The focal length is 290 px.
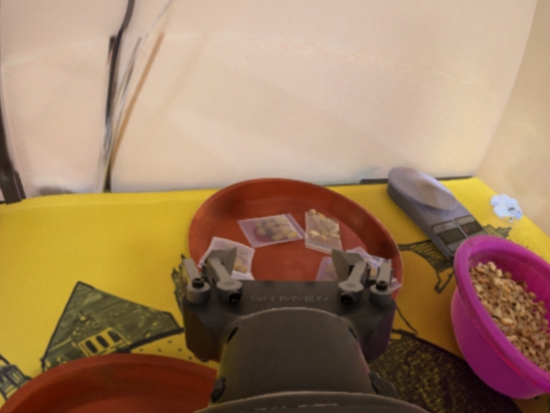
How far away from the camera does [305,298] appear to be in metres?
0.122

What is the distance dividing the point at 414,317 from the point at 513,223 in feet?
1.600

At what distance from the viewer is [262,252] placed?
335mm

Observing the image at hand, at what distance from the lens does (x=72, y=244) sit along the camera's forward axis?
280mm

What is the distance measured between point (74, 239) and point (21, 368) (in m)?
0.168

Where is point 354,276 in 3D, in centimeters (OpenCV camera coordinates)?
(3.7, 3.3, 13.0)

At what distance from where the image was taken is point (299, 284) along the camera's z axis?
137mm

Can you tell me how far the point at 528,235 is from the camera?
0.505 metres

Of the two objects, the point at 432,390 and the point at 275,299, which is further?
the point at 432,390

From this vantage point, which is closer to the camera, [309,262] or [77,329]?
[77,329]

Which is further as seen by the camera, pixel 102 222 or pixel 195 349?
pixel 102 222

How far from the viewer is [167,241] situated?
322mm

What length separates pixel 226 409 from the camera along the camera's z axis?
39 millimetres

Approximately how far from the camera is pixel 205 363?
215mm

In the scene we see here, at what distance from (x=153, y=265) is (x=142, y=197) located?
0.123 m

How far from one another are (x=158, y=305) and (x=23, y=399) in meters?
0.156

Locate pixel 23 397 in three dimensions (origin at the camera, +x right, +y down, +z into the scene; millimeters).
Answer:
(-177, 137, 119)
